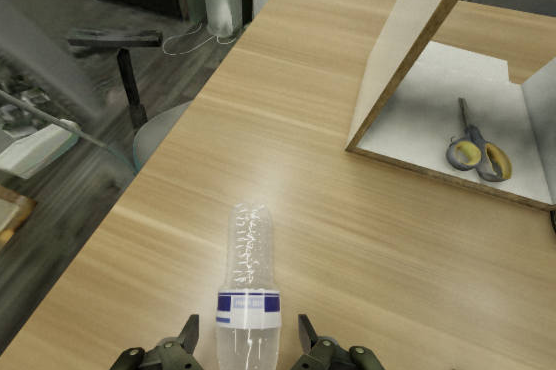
Does the scissors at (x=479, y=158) lie closer than 700 mm to the tips of the claw?
=> Yes
Does the surface at (x=364, y=196) lie closer than 100 mm to the tips of the claw?
=> No
Does the surface at (x=214, y=282) lie closer than 200 mm to the tips of the claw?
=> Yes
